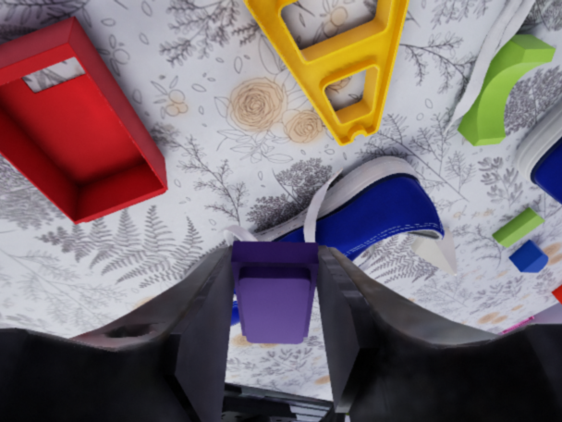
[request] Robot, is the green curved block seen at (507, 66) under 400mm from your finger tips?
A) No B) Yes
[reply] B
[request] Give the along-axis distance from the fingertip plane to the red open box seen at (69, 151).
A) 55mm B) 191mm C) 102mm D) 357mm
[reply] C
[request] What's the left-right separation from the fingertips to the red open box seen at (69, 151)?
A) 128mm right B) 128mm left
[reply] B
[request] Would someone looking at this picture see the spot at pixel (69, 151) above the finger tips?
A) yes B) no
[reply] A
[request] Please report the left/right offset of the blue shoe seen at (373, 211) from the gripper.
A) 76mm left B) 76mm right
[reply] B
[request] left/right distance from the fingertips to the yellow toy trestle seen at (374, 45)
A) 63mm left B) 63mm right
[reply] B
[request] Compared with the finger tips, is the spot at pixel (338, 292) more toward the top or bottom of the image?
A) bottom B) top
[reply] A
